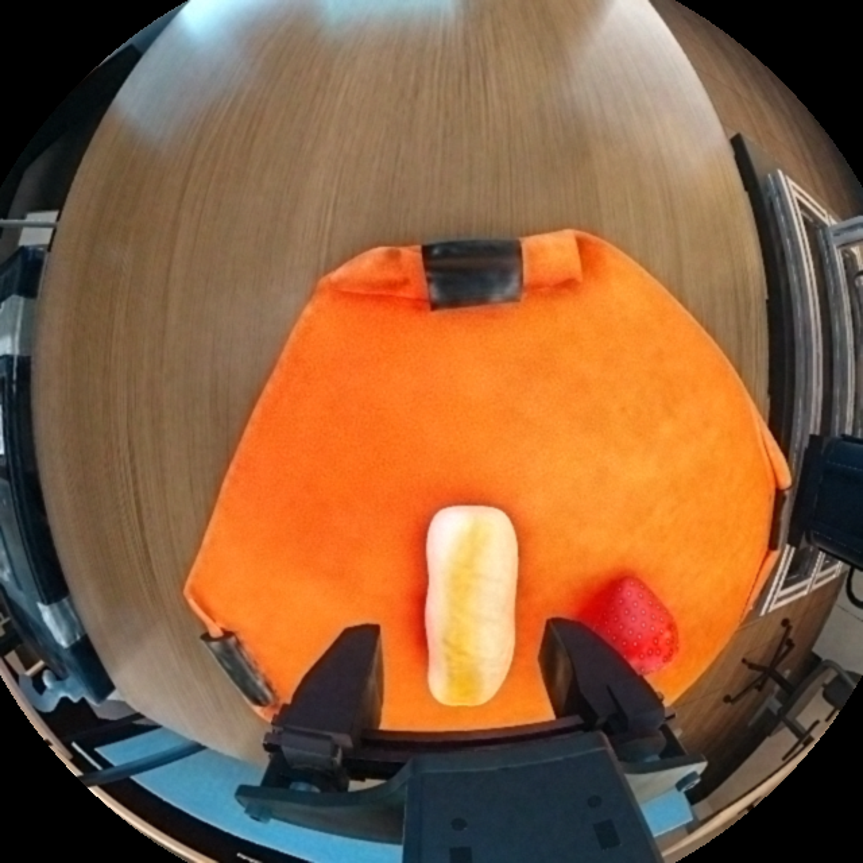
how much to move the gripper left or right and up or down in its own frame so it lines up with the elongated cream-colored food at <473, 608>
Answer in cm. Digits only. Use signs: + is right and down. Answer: 0.3, -1.2
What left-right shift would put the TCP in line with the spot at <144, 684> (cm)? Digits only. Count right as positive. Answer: -23.2
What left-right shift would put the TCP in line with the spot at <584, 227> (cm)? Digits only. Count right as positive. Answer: 5.0
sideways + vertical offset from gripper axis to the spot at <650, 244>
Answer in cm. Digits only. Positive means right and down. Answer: 8.2, -14.8
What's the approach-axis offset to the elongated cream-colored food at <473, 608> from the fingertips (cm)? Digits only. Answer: 0.5
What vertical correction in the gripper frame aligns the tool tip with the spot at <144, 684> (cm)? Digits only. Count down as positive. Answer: 12.9
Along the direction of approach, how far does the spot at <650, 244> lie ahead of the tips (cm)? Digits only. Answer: 2.9
